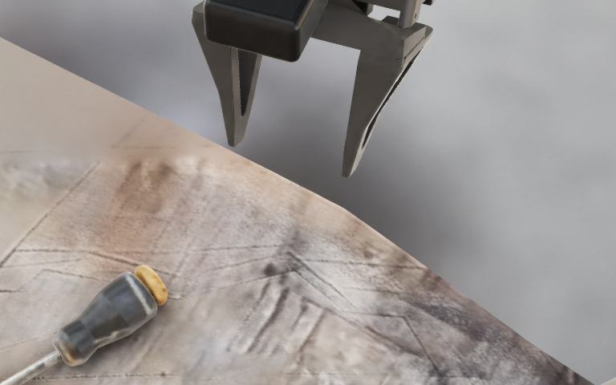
How far are the spot at pixel (574, 57) and the spot at pixel (281, 143) from each other?
(A) 0.07 metres
(B) 0.39 metres
(C) 0.22 metres
(D) 0.13 metres
B

What is the depth value of the spot at pixel (205, 151)?
(A) 1.58 metres
(B) 0.54 metres
(C) 0.92 metres
(D) 2.70 metres
C

Estimate the camera's range to the spot at pixel (469, 266).
(A) 0.91 metres
(B) 0.47 metres
(C) 3.43 metres
(D) 1.77 metres
D

Work out how far the spot at pixel (461, 252) is from the camera's viewpoint.
(A) 0.99 metres
(B) 1.78 metres
B

Depth reading at the spot at pixel (281, 143)?
(A) 1.88 metres
(B) 1.02 metres
A

